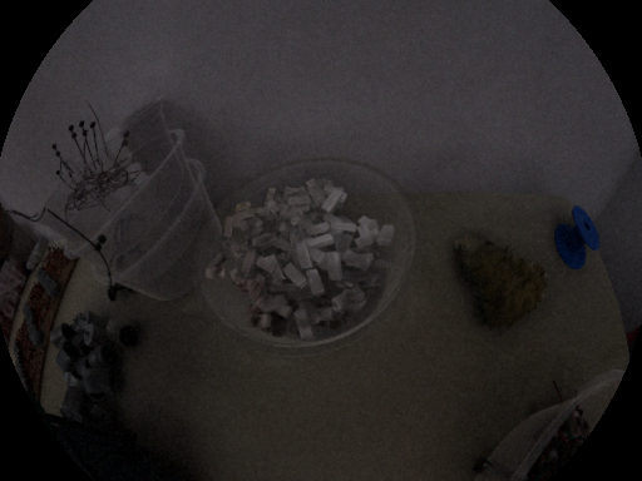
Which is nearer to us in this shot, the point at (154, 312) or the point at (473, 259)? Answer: The point at (473, 259)
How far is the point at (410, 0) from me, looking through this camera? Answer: 0.073 metres
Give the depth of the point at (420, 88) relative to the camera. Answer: 0.122 metres
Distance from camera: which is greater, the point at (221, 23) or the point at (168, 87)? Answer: The point at (168, 87)
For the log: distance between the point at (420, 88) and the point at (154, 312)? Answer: 0.285 metres
